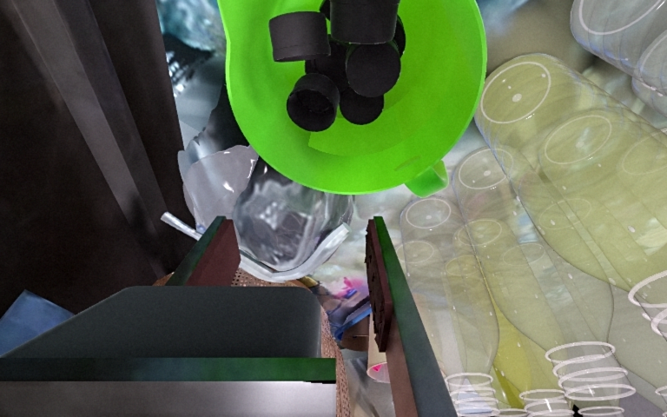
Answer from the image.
1. Tell me the horizontal and vertical moves to align the end effector with the black cap at x=319, y=107. Reply in plain English.
The move is 0.003 metres right and 0.029 metres up.
2. Am I, at my fingertips, closer than 0.2 metres to point x=388, y=153?
Yes.
3. Say how far the tool tip is from point x=256, y=176. Reply in plain English.
Roughly 0.098 metres.
4. Point x=217, y=149 is to the right of the end effector, true?
No.
5. Moving forward 0.2 metres along where it's aimed, does the hand stay short of the black cap at x=319, y=107?
No.
